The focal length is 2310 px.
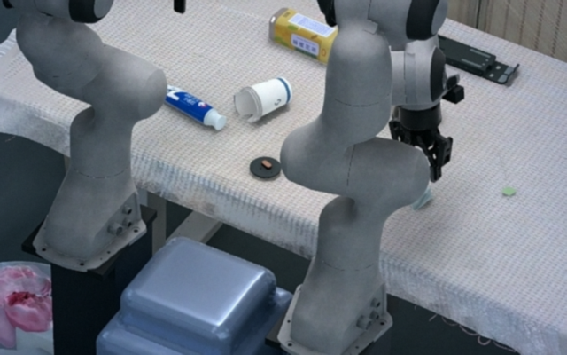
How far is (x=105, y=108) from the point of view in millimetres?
4034

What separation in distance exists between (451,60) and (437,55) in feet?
1.971

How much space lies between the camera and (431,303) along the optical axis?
4.243 meters

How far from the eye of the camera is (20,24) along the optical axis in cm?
380.8

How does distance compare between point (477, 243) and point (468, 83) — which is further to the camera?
point (468, 83)

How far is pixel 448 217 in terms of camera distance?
4336 mm

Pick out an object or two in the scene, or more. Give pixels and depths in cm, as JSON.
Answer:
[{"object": "long black slab", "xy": [482, 59], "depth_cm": 468.4}, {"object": "black round kettle lid", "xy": [262, 171], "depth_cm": 439.6}, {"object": "white paper cup", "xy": [272, 90], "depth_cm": 451.7}]

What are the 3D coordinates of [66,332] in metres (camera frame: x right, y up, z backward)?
(-0.415, -0.296, -4.421)

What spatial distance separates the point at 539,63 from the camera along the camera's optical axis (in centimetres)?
470.6

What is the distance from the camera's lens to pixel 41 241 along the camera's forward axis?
4.216m

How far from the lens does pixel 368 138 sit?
3.794 meters

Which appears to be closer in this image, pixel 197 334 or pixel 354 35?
pixel 354 35

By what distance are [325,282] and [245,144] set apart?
54.2cm

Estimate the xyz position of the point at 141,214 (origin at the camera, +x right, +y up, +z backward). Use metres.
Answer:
(-0.264, -0.068, -4.289)

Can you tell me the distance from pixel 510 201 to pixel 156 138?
0.695 metres

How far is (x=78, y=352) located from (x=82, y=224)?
37.9 cm

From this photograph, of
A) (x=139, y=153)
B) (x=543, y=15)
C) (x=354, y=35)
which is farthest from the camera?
(x=543, y=15)

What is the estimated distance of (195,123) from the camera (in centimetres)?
451.8
